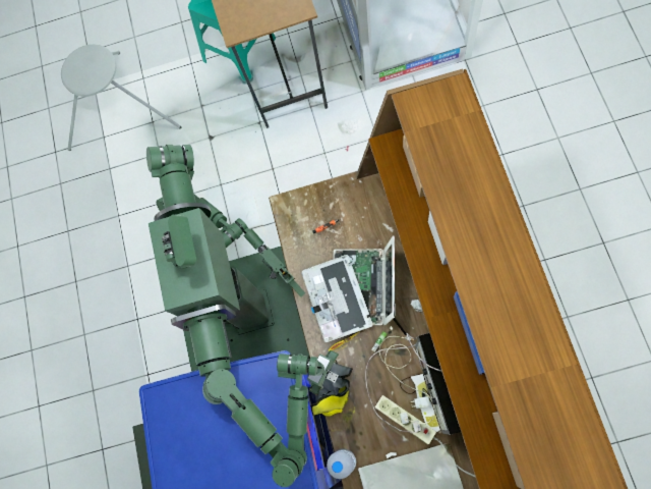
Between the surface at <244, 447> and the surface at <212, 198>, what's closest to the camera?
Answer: The surface at <244, 447>
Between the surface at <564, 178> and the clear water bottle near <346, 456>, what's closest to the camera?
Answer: The clear water bottle near <346, 456>
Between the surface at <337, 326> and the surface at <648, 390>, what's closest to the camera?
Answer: The surface at <337, 326>
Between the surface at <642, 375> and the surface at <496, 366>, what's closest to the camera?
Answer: The surface at <496, 366>
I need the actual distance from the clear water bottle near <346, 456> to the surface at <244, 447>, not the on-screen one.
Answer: Around 0.34 metres
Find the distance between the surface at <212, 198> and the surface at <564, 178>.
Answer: Around 1.88 metres
